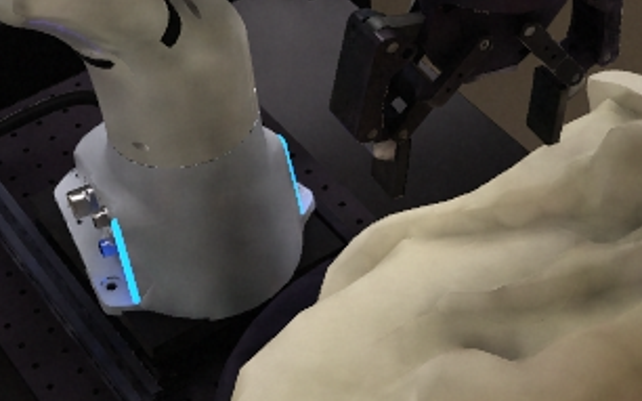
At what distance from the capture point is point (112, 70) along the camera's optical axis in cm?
111.9

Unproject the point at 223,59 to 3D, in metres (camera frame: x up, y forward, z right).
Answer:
(0.094, 1.139, -0.065)

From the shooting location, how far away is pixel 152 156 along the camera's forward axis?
46.32 inches

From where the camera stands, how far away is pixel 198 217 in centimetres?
121.3

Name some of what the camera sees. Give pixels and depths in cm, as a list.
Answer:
- cream lumpy mound (607, 349): 81.5 cm

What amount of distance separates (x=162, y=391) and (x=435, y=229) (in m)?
0.358

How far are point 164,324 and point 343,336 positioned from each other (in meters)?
0.410

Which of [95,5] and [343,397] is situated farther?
[95,5]

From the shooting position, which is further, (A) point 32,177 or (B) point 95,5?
(A) point 32,177

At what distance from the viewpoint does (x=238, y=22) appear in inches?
45.85

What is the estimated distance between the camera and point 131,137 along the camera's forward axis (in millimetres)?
1172

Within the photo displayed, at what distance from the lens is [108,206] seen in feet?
4.097

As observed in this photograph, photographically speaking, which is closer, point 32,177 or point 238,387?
point 238,387

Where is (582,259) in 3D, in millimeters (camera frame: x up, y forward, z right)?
(-30, 875, 134)

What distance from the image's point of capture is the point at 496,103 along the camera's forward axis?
109.99 inches

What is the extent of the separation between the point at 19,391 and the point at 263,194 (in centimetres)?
24.4

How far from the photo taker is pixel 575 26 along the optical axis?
85.6cm

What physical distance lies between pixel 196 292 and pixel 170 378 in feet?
0.227
